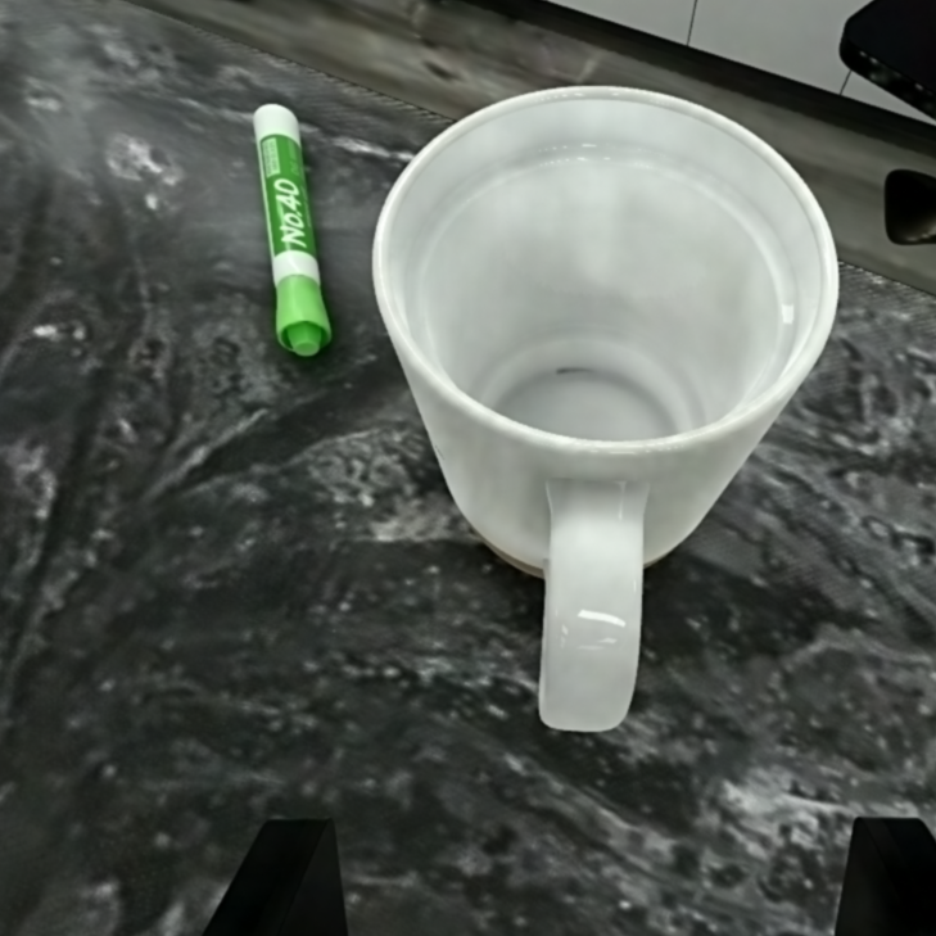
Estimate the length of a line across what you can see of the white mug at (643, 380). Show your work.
True size ~ 8.3 cm
Edge pixels: (438, 460), (837, 306)
Size in pixels = sqrt((837 - 438)**2 + (460 - 306)**2) = 428 px
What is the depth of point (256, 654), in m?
0.199
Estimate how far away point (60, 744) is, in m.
0.189
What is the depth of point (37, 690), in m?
0.195
